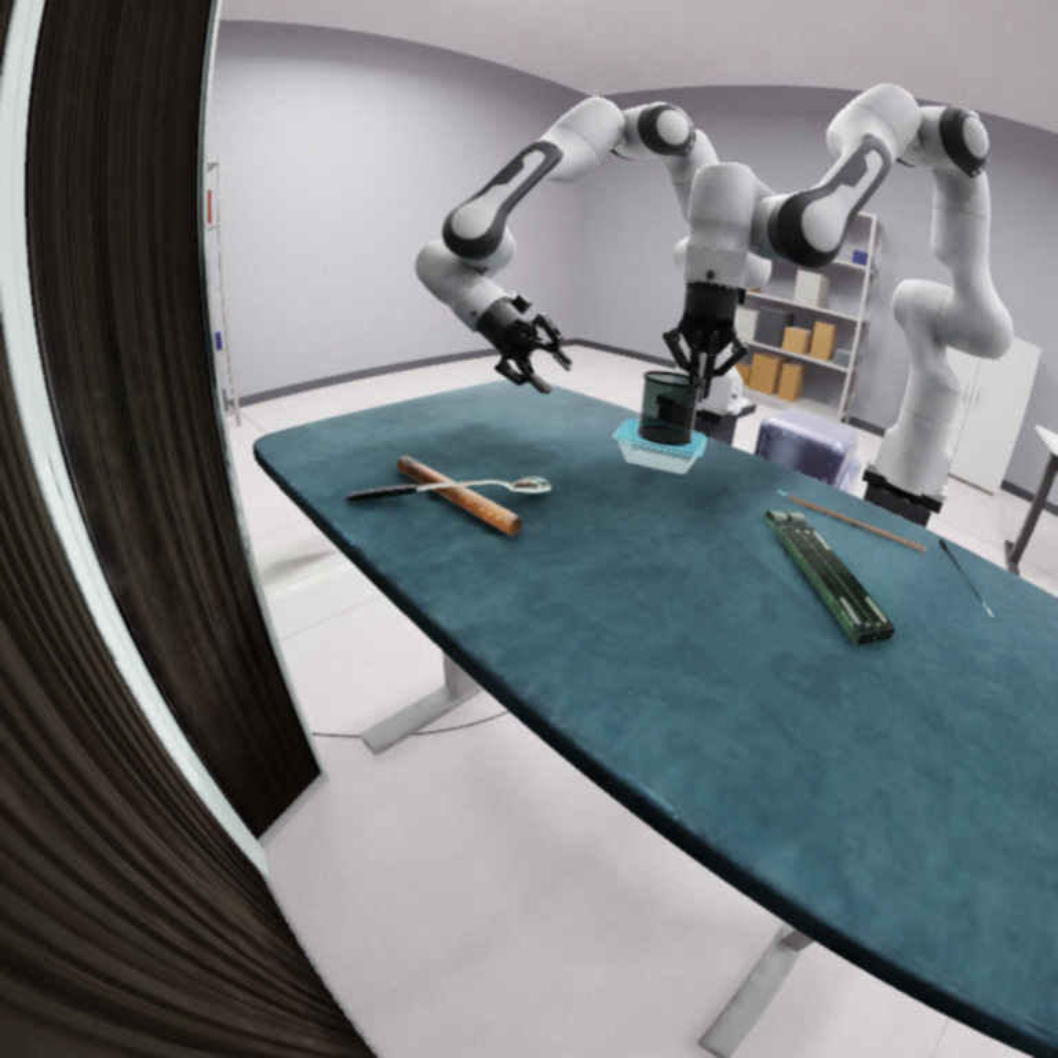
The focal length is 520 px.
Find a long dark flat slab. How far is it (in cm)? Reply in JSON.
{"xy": [850, 598], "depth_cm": 50.0}
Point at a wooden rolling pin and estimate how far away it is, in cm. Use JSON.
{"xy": [489, 513], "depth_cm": 61.9}
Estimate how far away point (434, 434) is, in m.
0.899
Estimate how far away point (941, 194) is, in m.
0.546
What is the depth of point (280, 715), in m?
0.865
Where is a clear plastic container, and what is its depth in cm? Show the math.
Location: (649, 460)
Endpoints: (622, 452), (690, 466)
Size in pixels = √((690 − 622)² + (466 − 452)²) = 69 px
Real size ≈ 10.9 cm
Depth = focal length × real size ÷ size in pixels = 520 × 10.9 ÷ 69 = 82.1 cm
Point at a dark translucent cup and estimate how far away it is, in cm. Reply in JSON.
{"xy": [677, 400], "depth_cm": 70.2}
